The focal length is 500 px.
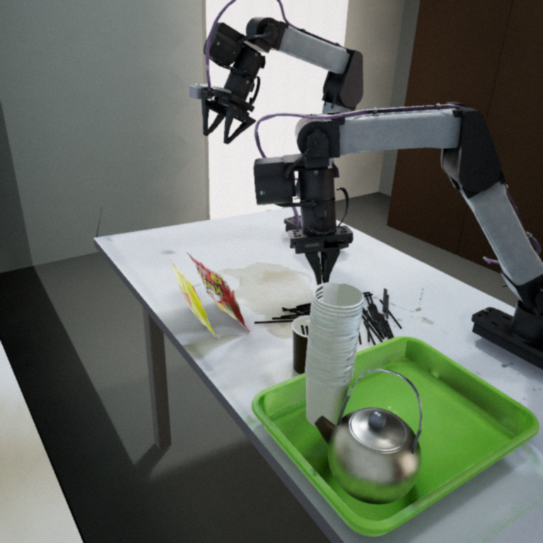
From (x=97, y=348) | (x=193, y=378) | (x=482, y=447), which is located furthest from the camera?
(x=97, y=348)

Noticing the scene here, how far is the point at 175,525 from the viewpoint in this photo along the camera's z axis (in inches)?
56.48

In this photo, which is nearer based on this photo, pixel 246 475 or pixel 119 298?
pixel 246 475

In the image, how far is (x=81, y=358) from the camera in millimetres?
2113

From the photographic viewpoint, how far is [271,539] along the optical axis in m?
1.408

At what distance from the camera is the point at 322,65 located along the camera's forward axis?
117.6 cm

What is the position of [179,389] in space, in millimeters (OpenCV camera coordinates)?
(-356, 461, 1956)

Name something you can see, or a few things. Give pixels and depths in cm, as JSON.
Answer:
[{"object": "red snack bag", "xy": [222, 301], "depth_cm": 98.0}, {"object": "yellow snack bag", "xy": [192, 294], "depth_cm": 92.5}, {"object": "steel kettle", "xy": [375, 477], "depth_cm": 61.6}]

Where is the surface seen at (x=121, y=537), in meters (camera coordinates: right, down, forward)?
(-0.417, 0.739, 1.396)

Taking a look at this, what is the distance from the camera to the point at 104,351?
7.096 feet

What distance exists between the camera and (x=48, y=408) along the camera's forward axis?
1.839 metres

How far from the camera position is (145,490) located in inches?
60.53

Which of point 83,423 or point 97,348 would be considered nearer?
point 83,423

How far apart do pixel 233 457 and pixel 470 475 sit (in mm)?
1140

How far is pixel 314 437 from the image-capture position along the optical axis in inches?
29.68

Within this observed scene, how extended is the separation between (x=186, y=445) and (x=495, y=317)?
1136 mm

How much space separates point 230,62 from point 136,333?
4.932ft

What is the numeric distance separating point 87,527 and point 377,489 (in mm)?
1126
